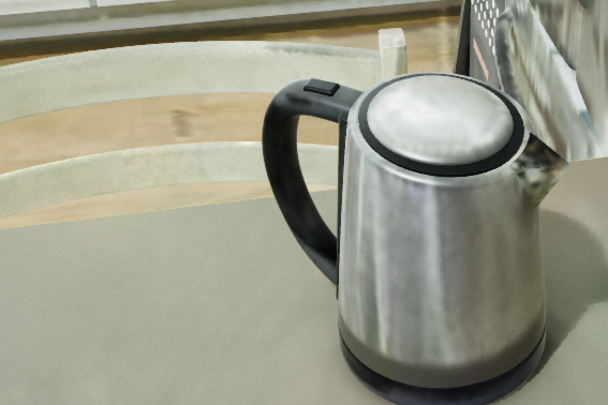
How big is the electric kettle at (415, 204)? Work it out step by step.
Actual span: about 19.1 cm
Opposite edges: (415, 72), (415, 385)
Span in pixels = 385 - 72 = 313 px
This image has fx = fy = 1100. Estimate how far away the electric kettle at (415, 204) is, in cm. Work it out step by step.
Distance from the camera = focal length * actual span / span in pixels = 1100 * 19.1 / 313 = 67.1 cm
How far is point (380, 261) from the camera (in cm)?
64.7
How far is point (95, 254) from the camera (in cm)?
82.0
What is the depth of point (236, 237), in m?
0.83
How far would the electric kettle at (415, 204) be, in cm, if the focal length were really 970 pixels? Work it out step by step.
Distance from the camera = focal length * actual span / span in pixels = 970 * 19.1 / 313 = 59.2 cm
